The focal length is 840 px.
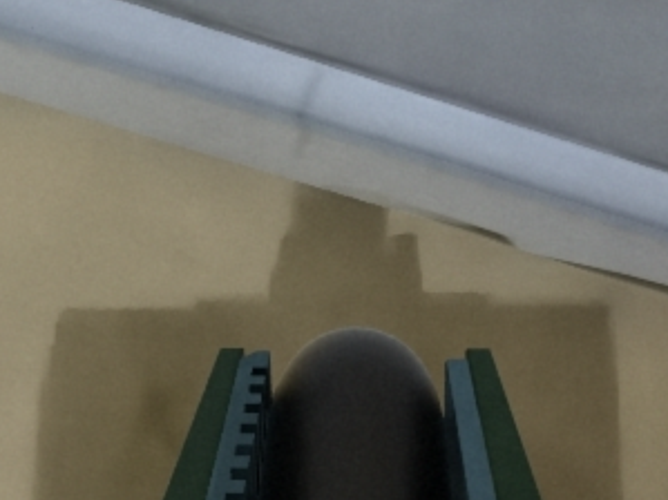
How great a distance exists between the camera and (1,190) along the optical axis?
0.844ft

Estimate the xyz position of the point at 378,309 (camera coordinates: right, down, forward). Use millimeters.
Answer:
(14, 17, 258)

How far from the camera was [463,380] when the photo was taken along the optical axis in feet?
0.383

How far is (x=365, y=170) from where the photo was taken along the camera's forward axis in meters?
0.219

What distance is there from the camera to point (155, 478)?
250 mm

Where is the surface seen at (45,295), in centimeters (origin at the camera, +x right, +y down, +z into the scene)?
(-8.5, 1.3, 25.4)

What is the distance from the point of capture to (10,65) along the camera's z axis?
0.220 meters

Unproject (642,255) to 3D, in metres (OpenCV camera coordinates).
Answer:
(0.081, 0.001, 0.218)

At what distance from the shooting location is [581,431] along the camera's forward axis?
0.257m

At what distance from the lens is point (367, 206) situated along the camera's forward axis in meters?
0.261

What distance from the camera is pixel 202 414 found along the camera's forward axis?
111 millimetres

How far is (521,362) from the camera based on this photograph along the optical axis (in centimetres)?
25.8
